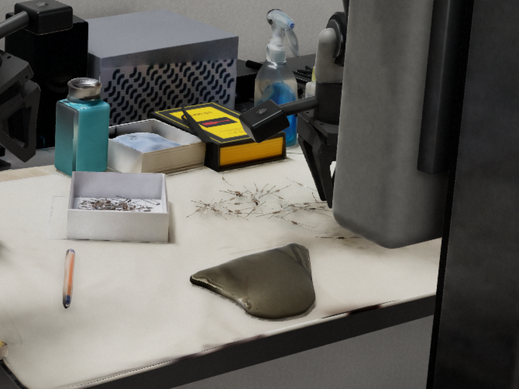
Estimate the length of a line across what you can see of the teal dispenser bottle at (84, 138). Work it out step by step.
Real size ~ 6.3 cm
Endpoints: (55, 137), (108, 139)
Apparent size = sqrt((108 - 55)**2 + (139 - 137)**2) = 53 px
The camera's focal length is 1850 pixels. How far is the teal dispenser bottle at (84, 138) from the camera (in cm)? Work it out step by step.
Depth = focal length * real size / apparent size = 1850 * 6.3 / 53 = 219.9 cm
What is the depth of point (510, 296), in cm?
159.6
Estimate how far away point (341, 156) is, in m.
1.70
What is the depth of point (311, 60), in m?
2.77
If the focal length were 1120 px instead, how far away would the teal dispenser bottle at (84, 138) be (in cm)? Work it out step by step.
Depth = focal length * real size / apparent size = 1120 * 6.3 / 53 = 133.1 cm
